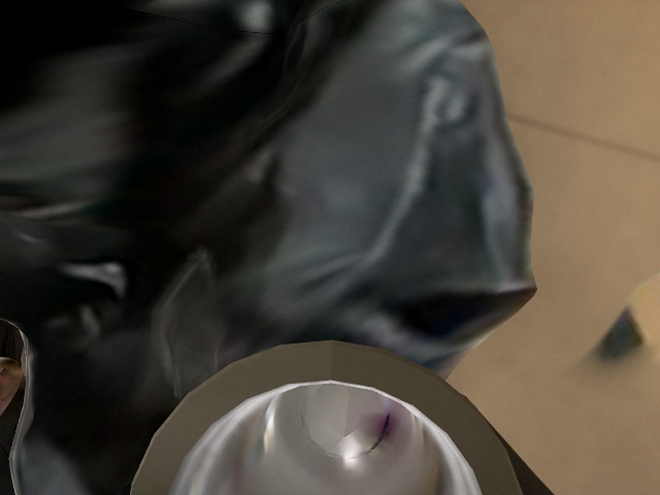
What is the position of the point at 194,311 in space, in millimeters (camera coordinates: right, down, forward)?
(-35, 17, 155)

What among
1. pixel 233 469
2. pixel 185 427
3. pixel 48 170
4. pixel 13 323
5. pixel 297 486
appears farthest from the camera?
pixel 13 323

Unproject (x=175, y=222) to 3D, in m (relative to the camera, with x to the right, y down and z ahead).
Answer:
(-0.041, -0.007, 0.157)

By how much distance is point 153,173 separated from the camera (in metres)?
0.145

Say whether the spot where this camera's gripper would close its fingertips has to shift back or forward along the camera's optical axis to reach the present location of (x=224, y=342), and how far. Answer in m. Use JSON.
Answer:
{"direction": "forward", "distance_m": 0.039}

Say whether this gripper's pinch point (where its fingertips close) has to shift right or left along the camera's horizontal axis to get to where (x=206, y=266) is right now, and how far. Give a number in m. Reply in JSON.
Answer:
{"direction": "left", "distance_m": 0.035}

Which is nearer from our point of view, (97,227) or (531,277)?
(97,227)

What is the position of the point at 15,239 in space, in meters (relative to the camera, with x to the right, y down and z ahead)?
(-0.081, -0.002, 0.153)

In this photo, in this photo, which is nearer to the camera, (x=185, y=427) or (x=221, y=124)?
(x=185, y=427)

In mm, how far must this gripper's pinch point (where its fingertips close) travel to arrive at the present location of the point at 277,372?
45

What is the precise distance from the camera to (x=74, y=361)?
0.174m

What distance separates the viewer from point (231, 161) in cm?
15.0

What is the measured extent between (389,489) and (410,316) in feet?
0.221

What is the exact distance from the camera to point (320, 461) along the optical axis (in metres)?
0.110

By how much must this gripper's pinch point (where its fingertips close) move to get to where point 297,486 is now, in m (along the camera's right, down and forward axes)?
(-0.007, 0.011, 0.002)

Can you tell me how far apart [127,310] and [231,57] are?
0.081 m

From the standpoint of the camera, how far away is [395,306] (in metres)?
0.160

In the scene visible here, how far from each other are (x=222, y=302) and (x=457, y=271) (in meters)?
0.067

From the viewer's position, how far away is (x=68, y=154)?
12.9 cm

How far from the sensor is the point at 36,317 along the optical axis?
0.173 m

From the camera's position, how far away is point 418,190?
0.161 meters

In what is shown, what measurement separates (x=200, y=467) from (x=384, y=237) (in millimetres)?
106

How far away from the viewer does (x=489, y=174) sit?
6.32 inches

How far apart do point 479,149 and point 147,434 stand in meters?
0.120

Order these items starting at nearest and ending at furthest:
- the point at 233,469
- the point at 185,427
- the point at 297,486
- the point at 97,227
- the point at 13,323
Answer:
the point at 185,427, the point at 233,469, the point at 297,486, the point at 97,227, the point at 13,323

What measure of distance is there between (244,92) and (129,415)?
0.095m

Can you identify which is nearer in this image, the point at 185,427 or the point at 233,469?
the point at 185,427
